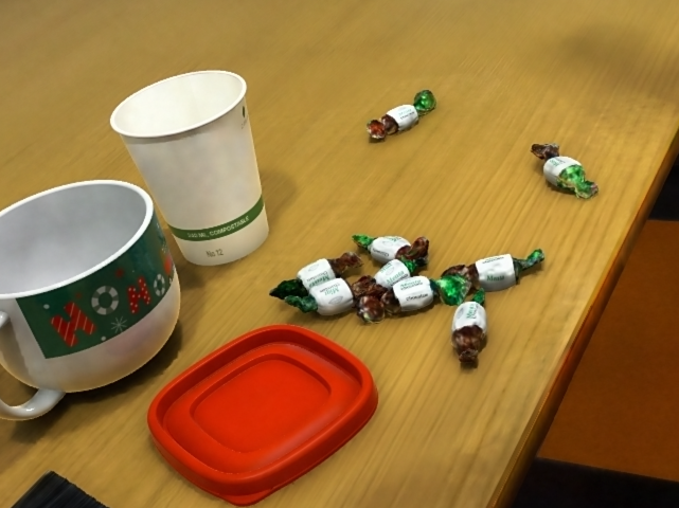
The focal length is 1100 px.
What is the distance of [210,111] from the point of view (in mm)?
751

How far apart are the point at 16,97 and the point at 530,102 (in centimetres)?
52.0

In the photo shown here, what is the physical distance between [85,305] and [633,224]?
0.333m

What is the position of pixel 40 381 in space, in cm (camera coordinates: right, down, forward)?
(-16.9, 7.2, 62.6)

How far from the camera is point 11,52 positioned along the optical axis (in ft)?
3.907

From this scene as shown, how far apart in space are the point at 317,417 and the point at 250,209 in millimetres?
197

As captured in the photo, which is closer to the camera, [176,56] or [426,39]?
[426,39]

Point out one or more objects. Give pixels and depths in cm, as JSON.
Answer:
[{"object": "white paper cup", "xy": [222, 203], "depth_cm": 71.0}, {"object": "candy", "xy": [489, 268], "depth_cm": 64.3}, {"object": "white mug", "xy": [90, 321], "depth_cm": 60.3}, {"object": "red lid", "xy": [254, 445], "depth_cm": 57.1}]

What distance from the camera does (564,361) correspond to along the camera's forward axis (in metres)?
0.582

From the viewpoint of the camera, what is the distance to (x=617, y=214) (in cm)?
68.4

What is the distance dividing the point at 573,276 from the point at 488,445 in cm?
14.2

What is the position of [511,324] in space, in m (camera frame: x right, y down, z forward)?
(0.097, 0.040, 0.617)

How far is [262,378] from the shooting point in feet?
2.023

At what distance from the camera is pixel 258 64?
101.3cm

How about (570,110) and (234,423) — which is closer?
(234,423)

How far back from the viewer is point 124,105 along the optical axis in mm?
724

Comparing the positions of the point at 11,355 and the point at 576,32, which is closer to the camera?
the point at 11,355

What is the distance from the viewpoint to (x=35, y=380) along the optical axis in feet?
2.057
